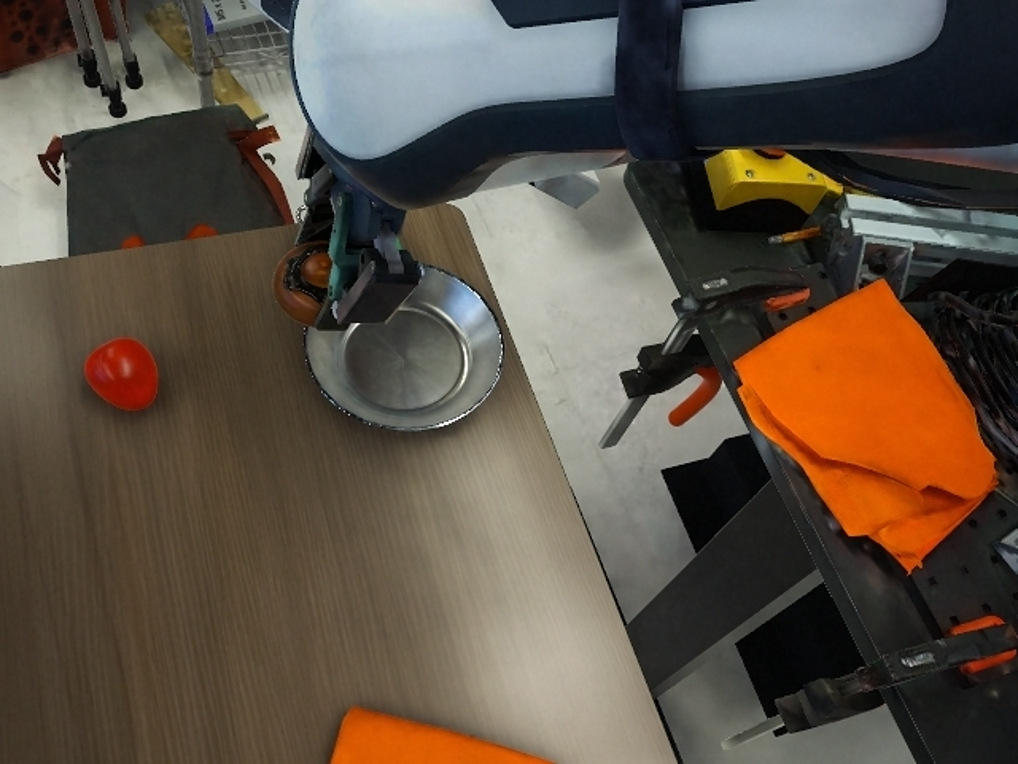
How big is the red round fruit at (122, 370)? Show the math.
Real size ≈ 4.6 cm
Edges: (98, 346), (152, 401)
Size in the image = √((152 - 98)² + (401 - 346)²) = 77 px
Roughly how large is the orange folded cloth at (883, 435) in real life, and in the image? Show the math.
Real size ≈ 16.5 cm
Edges: (796, 322), (954, 526)
Size in the image = √((954 - 796)² + (526 - 322)²) = 258 px
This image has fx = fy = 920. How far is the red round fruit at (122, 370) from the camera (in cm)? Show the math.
Distance from the camera = focal length · real size / size in the image = 920 · 4.6 / 77 = 55.0 cm
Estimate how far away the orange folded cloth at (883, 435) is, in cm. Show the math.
Distance from the camera = focal length · real size / size in the image = 920 · 16.5 / 258 = 58.8 cm
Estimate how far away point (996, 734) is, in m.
0.539
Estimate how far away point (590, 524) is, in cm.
138.6
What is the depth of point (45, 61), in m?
1.656
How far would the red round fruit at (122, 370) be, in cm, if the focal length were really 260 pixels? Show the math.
Distance from the camera = focal length · real size / size in the image = 260 · 4.6 / 77 = 15.5 cm
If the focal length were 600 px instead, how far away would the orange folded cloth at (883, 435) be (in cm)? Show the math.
Distance from the camera = focal length · real size / size in the image = 600 · 16.5 / 258 = 38.4 cm
